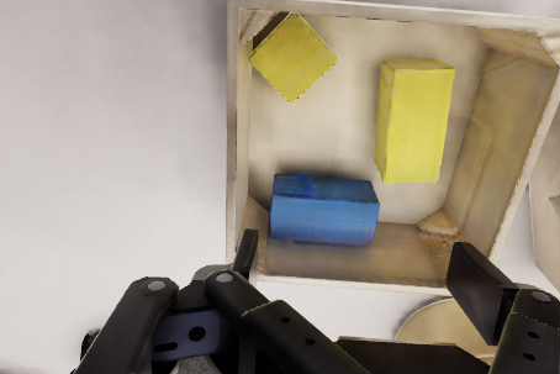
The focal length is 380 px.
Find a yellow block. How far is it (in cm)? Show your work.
Location: (402, 112)
Edge pixels: (409, 182), (418, 58)
Span in pixels = √((418 − 409)² + (182 − 58)²) = 124 px
Real span ≈ 6.3 cm
Depth = focal length × real span ÷ span in pixels = 380 × 6.3 ÷ 124 = 19.3 cm
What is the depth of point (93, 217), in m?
0.25
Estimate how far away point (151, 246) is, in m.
0.26
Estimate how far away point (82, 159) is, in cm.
23.2
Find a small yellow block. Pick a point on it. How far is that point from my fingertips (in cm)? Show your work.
Where the fingertips would meet: at (350, 244), depth ≈ 16.9 cm
Small yellow block: at (308, 53), depth ≈ 17.1 cm
Ahead = object depth − fingertip depth = 17.1 − 16.9 = 0.2 cm
Right of the fingertips ≈ -1.8 cm
Down from the fingertips ≈ -8.6 cm
Distance = √(ahead² + right² + down²) = √(0.2² + (-1.8)² + (-8.6)²) = 8.8 cm
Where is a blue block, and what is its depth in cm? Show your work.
Location: (358, 203)
Edge pixels: (271, 205), (378, 214)
Span in pixels = √((378 − 271)² + (214 − 205)²) = 107 px
Real span ≈ 5.9 cm
Depth = focal length × real span ÷ span in pixels = 380 × 5.9 ÷ 107 = 21.0 cm
